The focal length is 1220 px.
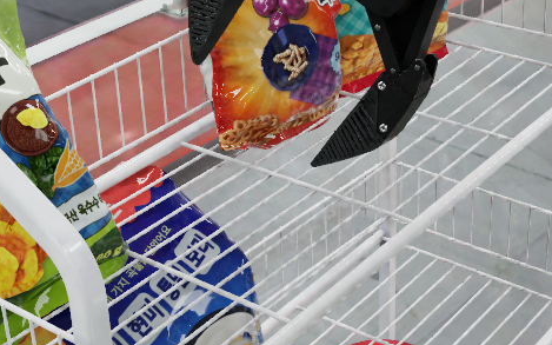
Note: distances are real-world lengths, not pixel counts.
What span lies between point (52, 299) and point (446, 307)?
161.0cm

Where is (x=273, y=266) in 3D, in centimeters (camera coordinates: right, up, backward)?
(-0.5, -19.5, -252.3)

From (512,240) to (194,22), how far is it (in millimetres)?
1948

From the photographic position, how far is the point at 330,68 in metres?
1.066

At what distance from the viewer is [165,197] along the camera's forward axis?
99.3 cm

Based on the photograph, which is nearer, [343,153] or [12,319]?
[343,153]

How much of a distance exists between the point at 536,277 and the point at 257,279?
567 mm

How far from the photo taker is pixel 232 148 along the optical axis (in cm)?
101.9

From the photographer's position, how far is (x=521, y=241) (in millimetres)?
2579

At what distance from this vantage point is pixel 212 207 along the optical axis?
107.73 inches

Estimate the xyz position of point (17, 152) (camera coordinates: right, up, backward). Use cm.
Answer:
(-17.6, 1.4, -82.8)

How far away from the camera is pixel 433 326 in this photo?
2.328 metres

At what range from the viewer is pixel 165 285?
965 millimetres

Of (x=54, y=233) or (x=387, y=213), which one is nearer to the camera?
(x=54, y=233)

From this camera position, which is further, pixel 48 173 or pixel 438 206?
pixel 438 206

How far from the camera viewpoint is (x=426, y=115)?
1.102 metres

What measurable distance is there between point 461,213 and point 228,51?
68.84 inches
